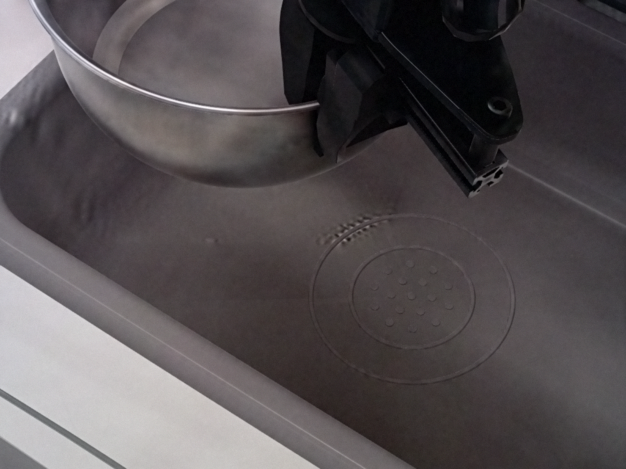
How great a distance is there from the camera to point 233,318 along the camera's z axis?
57.2 centimetres

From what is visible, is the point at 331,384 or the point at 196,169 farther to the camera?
the point at 331,384

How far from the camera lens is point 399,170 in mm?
606

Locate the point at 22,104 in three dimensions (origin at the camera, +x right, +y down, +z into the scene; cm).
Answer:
(-8.8, -4.0, 54.6)

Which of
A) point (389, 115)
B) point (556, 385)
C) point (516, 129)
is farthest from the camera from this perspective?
point (556, 385)

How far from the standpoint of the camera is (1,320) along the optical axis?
0.508m

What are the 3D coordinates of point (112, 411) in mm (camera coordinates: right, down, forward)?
(-55, 48, 490)

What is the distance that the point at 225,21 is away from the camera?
0.528 m

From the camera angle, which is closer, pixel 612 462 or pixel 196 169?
pixel 196 169

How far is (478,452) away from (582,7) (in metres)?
0.144

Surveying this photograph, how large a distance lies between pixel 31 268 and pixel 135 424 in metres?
0.058

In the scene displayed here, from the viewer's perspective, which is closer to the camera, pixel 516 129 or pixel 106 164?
pixel 516 129

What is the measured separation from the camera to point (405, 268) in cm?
58.3

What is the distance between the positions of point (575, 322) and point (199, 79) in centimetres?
14.7

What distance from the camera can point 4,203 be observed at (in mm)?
527

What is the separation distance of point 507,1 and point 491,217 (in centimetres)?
24.6

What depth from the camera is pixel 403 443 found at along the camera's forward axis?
54.4 centimetres

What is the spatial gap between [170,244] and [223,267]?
2.0 cm

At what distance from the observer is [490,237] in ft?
1.934

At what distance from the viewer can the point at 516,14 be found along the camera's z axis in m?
0.354

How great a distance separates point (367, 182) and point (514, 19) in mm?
250

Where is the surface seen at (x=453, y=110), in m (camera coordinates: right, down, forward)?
(0.031, -0.027, 0.397)

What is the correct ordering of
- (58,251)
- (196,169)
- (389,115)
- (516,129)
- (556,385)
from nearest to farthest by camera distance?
(516,129) < (389,115) < (196,169) < (58,251) < (556,385)
